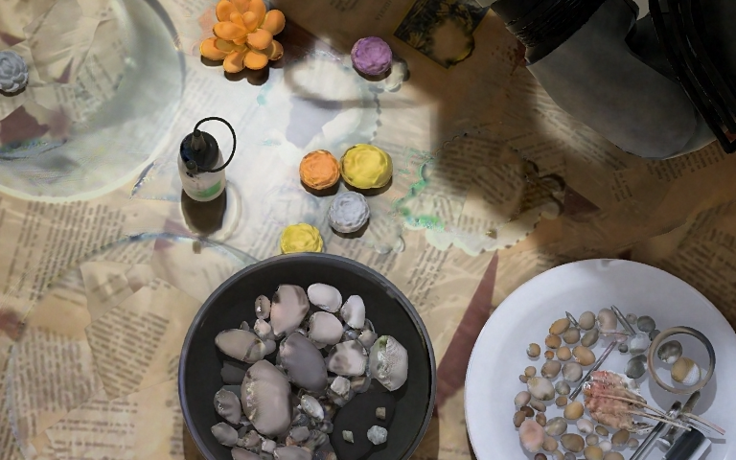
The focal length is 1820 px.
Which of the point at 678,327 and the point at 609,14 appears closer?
the point at 609,14

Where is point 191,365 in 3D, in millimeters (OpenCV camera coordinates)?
(-106, 81, 1089)

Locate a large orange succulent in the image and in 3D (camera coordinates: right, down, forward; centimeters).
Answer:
[242,45], at (-8.1, -11.9, 117.9)

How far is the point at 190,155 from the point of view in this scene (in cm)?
109.5

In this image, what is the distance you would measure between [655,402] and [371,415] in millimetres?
179

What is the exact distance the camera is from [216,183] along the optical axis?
113.1cm

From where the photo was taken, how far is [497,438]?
3.657ft

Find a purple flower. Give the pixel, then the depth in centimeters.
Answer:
(362, 52), 117.8 centimeters

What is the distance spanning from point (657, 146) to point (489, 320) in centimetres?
18.2

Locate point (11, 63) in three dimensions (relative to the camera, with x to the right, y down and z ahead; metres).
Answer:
(-0.229, -0.106, 1.167)

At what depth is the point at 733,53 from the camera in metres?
0.949

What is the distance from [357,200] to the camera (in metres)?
1.151

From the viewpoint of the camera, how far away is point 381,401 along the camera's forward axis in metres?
1.106

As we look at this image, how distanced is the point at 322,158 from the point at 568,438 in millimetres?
234

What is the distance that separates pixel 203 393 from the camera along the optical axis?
1.102 m

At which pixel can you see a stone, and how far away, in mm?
[222,402], 1093 mm

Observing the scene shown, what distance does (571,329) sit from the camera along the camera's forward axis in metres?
1.137

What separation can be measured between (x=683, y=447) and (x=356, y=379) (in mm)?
204
